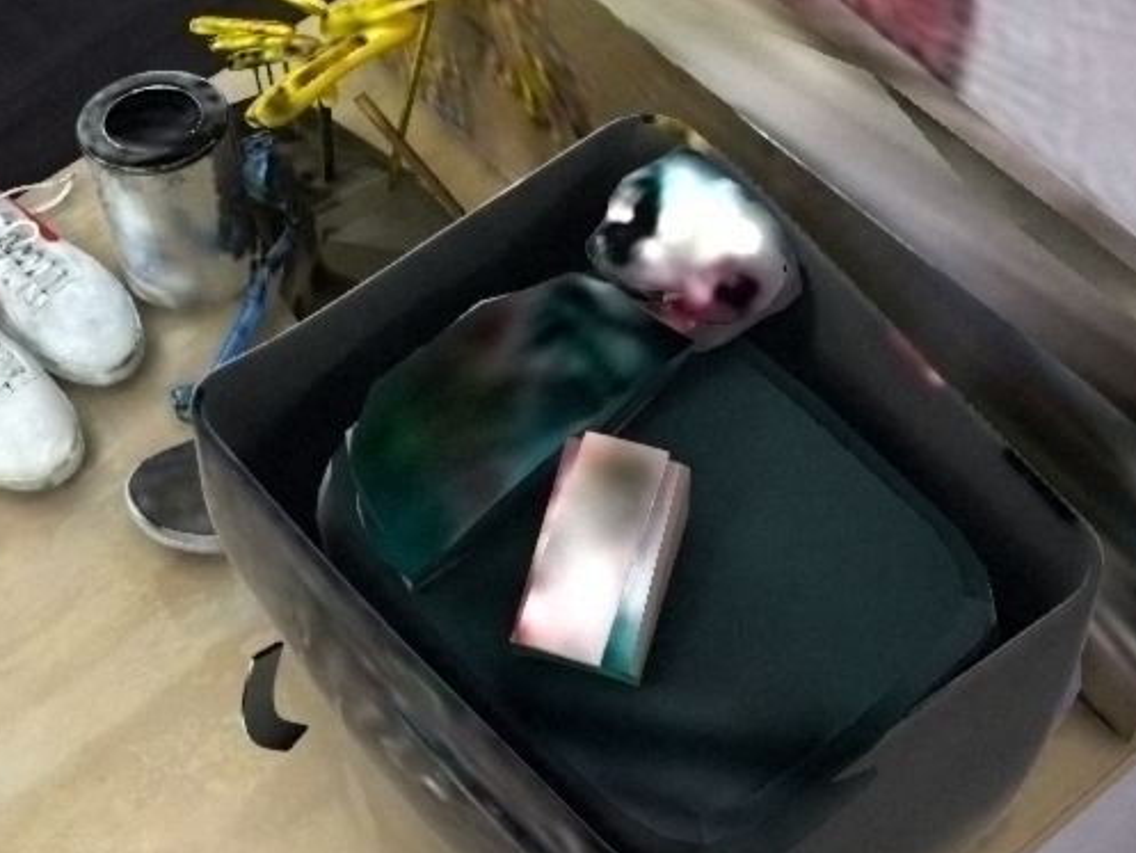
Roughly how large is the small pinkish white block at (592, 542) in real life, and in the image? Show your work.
Physical size ≈ 10.5 cm
Opposite edges: (556, 653), (626, 441)
Apparent size = √((626 − 556)² + (653 − 441)²) = 223 px
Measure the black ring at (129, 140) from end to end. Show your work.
Physical size ≈ 10.2 cm
Opposite edges: (77, 123), (230, 123)
Apparent size = 230 − 77 = 153 px
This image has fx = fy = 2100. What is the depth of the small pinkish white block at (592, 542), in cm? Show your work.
Depth = focal length × physical size ÷ apparent size = 2100 × 10.5 ÷ 223 = 98.9 cm
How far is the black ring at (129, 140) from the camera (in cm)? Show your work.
Depth = focal length × physical size ÷ apparent size = 2100 × 10.2 ÷ 153 = 140.0 cm
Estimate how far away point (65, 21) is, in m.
2.830
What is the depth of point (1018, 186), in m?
1.071
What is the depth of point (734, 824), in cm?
95.7
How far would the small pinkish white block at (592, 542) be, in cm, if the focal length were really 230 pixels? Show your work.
Depth = focal length × physical size ÷ apparent size = 230 × 10.5 ÷ 223 = 10.8 cm
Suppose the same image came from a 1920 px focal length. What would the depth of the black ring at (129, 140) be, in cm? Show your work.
Depth = focal length × physical size ÷ apparent size = 1920 × 10.2 ÷ 153 = 128.0 cm
